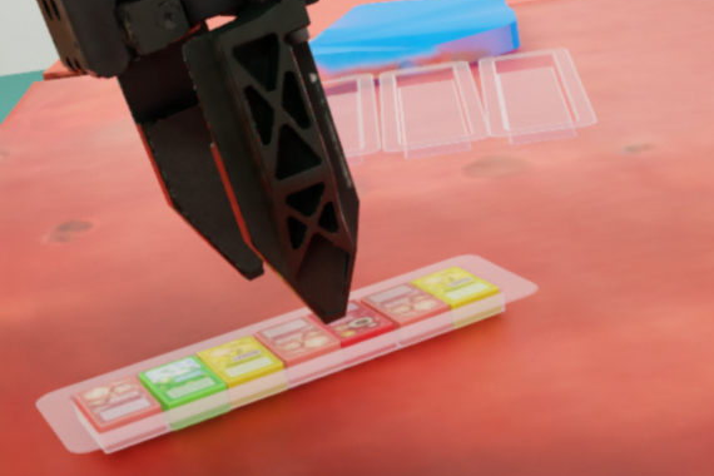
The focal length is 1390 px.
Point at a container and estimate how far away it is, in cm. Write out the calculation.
Pixel: (135, 405)
Edges: (53, 431), (518, 276)
Apparent span = √((518 - 53)² + (431 - 276)²) = 490 px
Actual span ≈ 13.7 cm
Depth = focal length × actual span / apparent span = 1390 × 13.7 / 490 = 38.9 cm
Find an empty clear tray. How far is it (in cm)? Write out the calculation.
Pixel: (512, 112)
Edges: (483, 103), (583, 89)
Apparent span = √((583 - 483)² + (103 - 89)²) = 101 px
Actual span ≈ 4.3 cm
Depth = focal length × actual span / apparent span = 1390 × 4.3 / 101 = 59.2 cm
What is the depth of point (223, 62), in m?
0.311
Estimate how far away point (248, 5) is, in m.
0.329
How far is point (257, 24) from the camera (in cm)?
31.1
